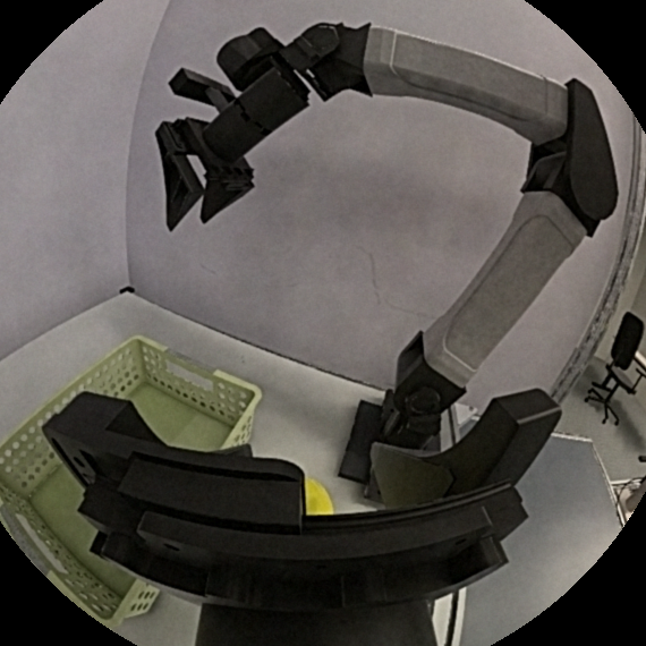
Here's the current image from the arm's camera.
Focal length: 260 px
Given 12 cm, is the light green plastic basket at pixel column 187, row 426 nearer the camera than that? Yes or no?
no
Of point column 408, row 326 and point column 210, row 203, which lies nearer to the camera? Tell me briefly.
Point column 210, row 203.
What distance separates point column 591, row 291 from the camera, in cm? Round it. Tell me briefly.
About 30 cm.
